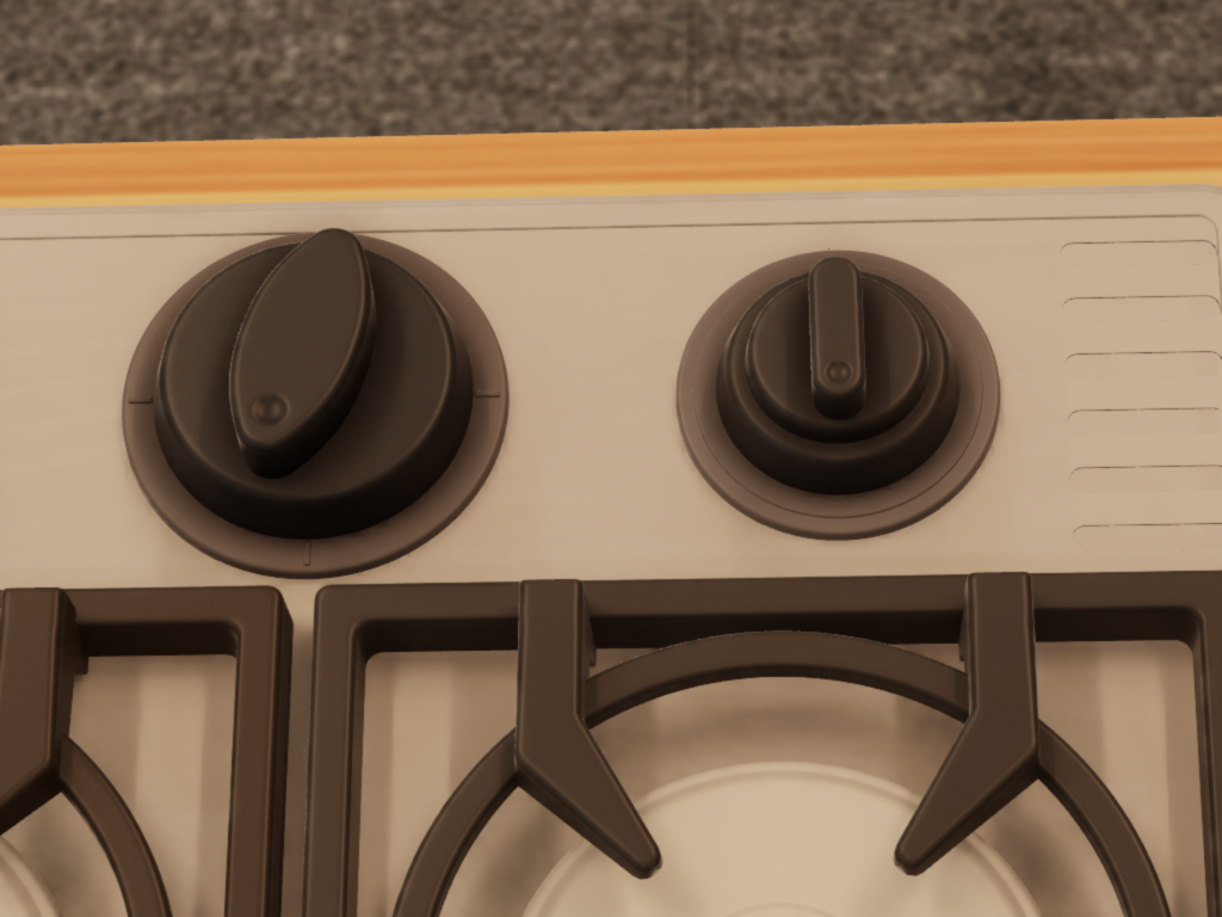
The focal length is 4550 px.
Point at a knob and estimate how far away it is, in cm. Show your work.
Pixel: (290, 426)
Opposite edges: (200, 502), (421, 281)
Apparent span = sqrt((421 - 200)**2 + (502 - 281)**2) = 313 px
True span ~ 4.7 cm
Depth = focal length * true span / apparent span = 4550 * 4.7 / 313 = 68.3 cm
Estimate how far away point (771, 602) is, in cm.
65.6
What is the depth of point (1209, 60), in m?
1.329
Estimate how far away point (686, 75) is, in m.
1.336
